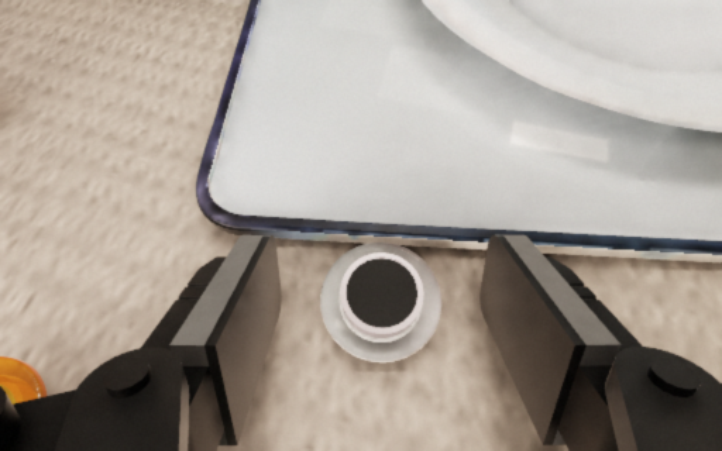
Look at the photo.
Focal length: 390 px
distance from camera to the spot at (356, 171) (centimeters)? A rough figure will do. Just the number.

11

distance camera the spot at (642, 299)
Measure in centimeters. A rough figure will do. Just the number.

10

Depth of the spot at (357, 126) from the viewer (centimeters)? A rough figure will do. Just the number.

12

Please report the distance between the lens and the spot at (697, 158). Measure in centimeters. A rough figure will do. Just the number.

11

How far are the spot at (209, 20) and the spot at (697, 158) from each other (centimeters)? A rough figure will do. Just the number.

17

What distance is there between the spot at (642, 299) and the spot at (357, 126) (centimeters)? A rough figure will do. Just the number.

9

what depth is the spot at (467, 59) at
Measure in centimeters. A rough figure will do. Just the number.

13

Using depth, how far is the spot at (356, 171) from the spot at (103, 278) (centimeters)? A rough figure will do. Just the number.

7

